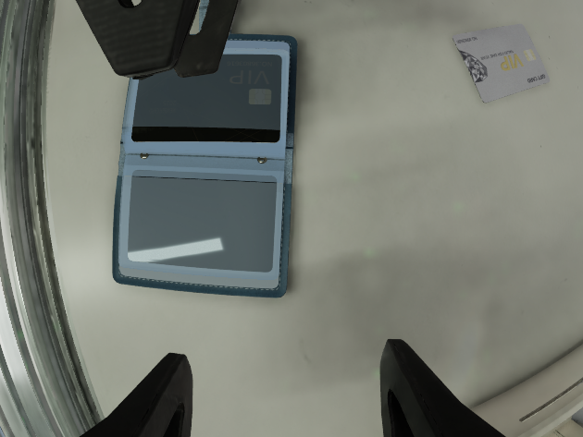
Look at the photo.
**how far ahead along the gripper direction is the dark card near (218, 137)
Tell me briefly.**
I'd say 11.5 cm.

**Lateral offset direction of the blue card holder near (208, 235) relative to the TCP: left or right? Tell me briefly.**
Looks like left.

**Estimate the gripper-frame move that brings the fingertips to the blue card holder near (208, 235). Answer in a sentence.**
The gripper should go 3.7 cm left, 1.1 cm down and 9.6 cm forward.

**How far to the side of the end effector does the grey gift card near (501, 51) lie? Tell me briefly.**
17.1 cm right, more or less.

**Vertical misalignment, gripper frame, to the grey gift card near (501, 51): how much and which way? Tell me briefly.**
It's 10.1 cm up.

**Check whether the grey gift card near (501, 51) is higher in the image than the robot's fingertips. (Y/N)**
Y.

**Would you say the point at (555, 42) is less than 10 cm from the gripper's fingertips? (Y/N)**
N

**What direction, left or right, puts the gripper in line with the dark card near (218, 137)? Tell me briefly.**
Left.

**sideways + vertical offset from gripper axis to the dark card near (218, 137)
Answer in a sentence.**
It's 3.1 cm left and 3.9 cm up in the gripper's frame.

